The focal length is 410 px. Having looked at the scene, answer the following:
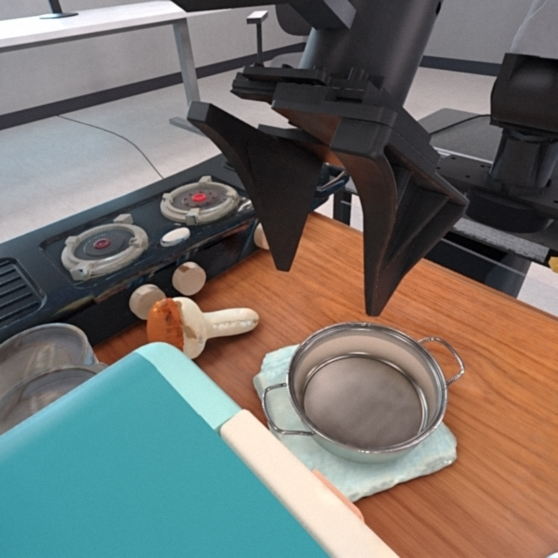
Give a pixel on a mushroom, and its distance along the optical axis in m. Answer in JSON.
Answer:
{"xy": [165, 322], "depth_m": 0.298}

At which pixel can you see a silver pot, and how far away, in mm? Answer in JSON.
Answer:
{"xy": [344, 396], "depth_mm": 281}

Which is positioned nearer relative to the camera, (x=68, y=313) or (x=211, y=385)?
(x=211, y=385)

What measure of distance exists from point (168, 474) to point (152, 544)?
0.015 meters

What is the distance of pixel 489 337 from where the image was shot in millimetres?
326

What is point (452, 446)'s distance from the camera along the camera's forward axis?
252 millimetres

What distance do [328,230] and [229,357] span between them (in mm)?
206

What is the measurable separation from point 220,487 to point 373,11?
0.193 metres

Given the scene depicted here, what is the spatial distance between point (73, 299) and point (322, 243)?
0.249 metres

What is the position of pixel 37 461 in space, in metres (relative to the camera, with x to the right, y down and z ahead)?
(-0.062, 0.047, 0.105)

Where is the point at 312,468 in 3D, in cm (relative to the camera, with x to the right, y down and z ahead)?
(2.0, 11.4, 24.5)

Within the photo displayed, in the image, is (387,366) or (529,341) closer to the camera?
(387,366)

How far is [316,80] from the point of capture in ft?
0.529

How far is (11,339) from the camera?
10.85 inches

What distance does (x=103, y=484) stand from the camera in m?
0.099

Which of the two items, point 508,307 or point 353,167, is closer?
point 353,167

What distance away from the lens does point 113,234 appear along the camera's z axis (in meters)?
0.394

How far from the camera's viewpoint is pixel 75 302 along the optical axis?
0.321 m

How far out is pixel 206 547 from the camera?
0.287 ft
